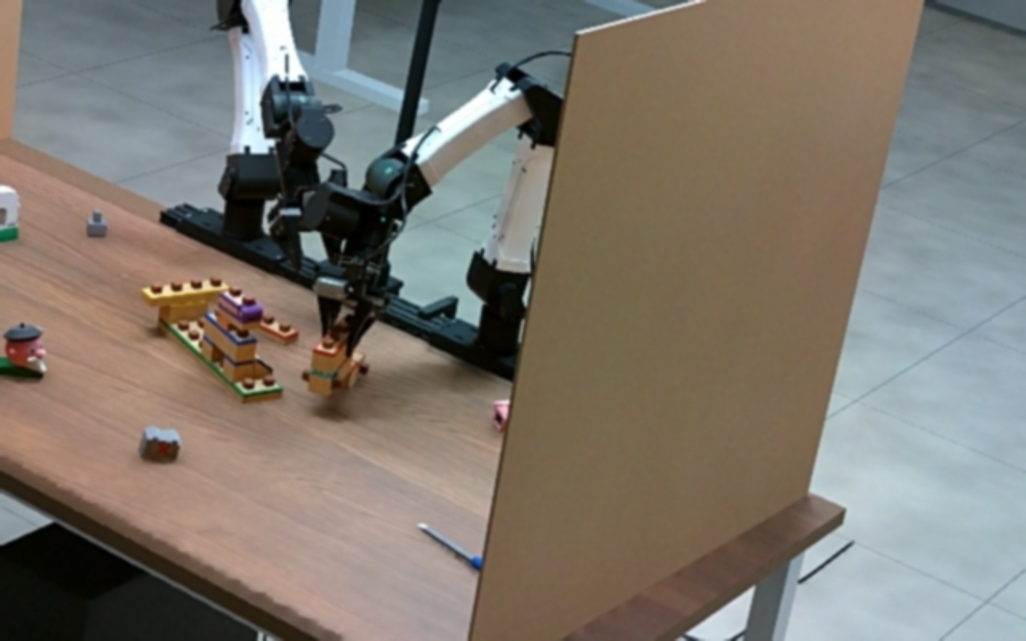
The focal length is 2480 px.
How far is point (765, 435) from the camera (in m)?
3.237
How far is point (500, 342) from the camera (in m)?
3.609
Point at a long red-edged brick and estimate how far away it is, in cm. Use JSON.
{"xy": [329, 361], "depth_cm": 337.0}
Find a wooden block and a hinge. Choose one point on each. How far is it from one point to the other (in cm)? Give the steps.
Wooden block: at (167, 314), depth ≈ 355.7 cm
Hinge: at (252, 313), depth ≈ 339.0 cm
Offset in the image plane ≈ 14.0 cm
Depth offset = 355.7 − 339.0 = 16.7 cm
Distance = √(offset in the image plane² + depth offset²) = √(14.0² + 16.7²) = 21.8 cm
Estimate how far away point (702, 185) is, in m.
2.838
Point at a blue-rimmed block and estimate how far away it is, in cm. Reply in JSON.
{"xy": [234, 342], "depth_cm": 340.3}
